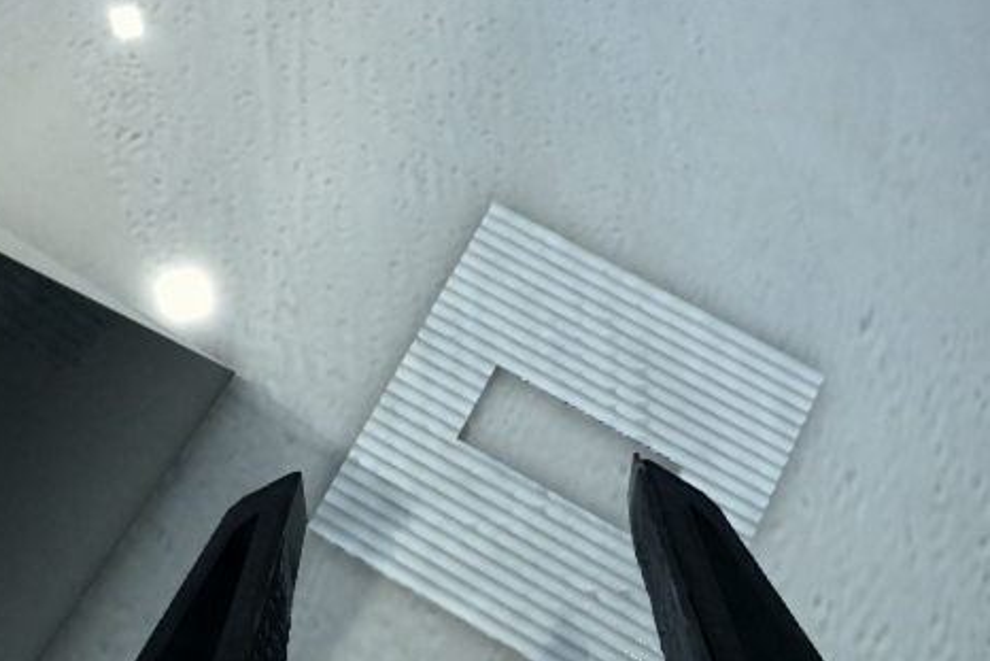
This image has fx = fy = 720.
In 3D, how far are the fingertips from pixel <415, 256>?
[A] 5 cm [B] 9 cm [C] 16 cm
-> C
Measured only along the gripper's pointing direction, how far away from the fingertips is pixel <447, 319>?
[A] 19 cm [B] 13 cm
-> B
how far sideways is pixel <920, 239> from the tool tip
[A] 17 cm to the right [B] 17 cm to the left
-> A
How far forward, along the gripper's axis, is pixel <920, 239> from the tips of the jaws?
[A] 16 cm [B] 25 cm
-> A
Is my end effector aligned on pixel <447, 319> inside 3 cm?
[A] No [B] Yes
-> A
